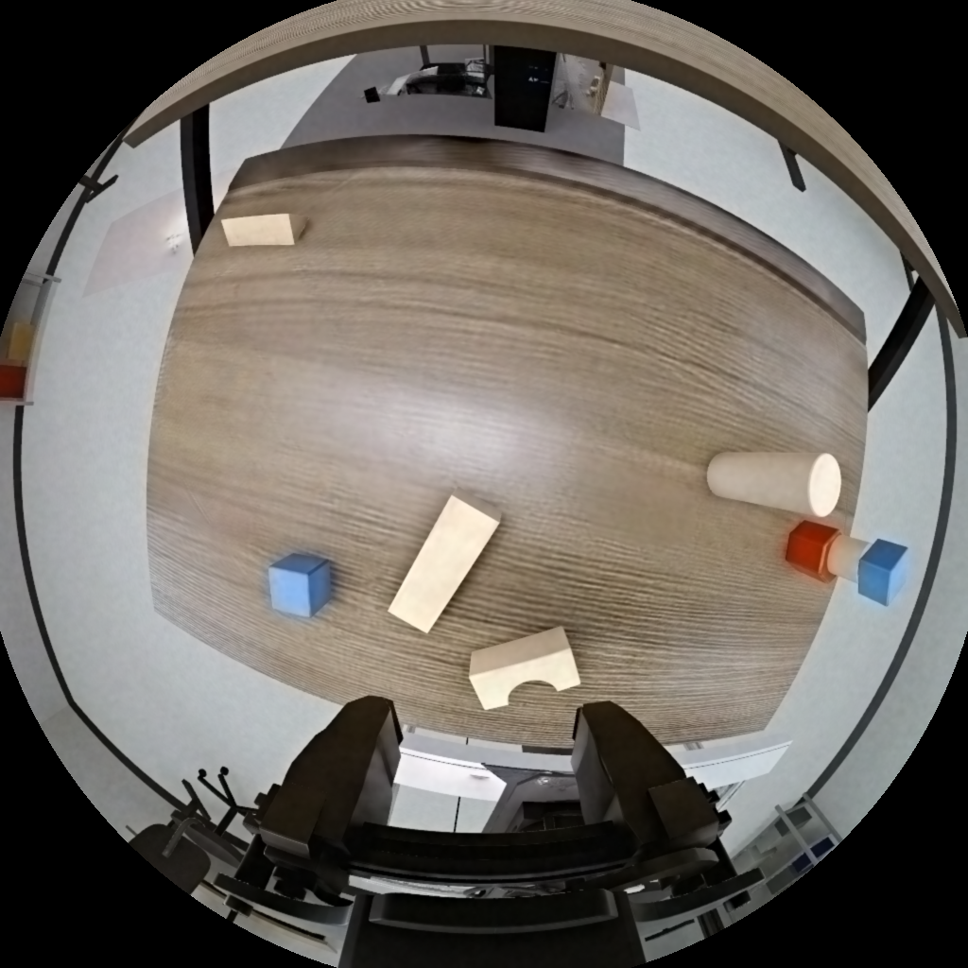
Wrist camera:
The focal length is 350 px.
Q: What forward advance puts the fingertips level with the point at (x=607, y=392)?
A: 12.3 cm
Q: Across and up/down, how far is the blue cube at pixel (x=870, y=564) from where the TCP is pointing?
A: 23.6 cm right, then 1.5 cm up
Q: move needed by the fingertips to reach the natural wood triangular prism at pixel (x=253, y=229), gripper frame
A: 17.2 cm left, then 24.4 cm up, then 12.1 cm forward
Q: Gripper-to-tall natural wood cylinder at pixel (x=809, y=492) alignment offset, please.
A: 14.0 cm right, then 6.2 cm up
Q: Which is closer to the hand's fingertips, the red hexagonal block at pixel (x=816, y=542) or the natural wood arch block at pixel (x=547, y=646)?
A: the natural wood arch block
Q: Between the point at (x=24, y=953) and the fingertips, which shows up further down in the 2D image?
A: the point at (x=24, y=953)
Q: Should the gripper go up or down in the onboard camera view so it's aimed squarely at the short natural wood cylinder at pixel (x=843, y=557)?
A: up
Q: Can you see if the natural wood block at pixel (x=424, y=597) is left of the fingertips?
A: yes
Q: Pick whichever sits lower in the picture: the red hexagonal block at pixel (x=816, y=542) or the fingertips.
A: the fingertips
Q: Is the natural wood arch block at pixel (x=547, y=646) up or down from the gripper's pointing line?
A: down
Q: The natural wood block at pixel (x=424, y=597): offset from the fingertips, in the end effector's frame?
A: 3.6 cm left, then 1.4 cm down, then 11.4 cm forward
